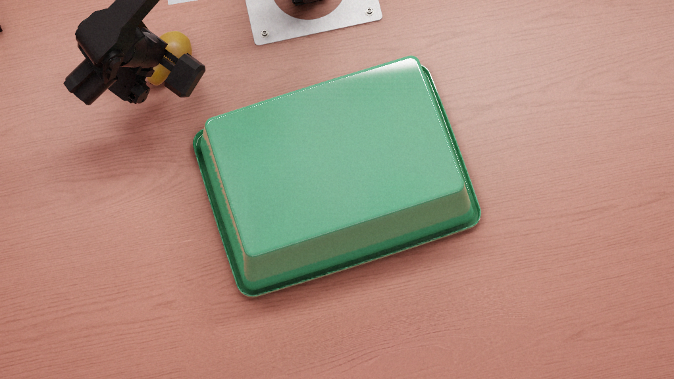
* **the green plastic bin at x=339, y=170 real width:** 0.41 m
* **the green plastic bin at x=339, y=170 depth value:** 2.41 m
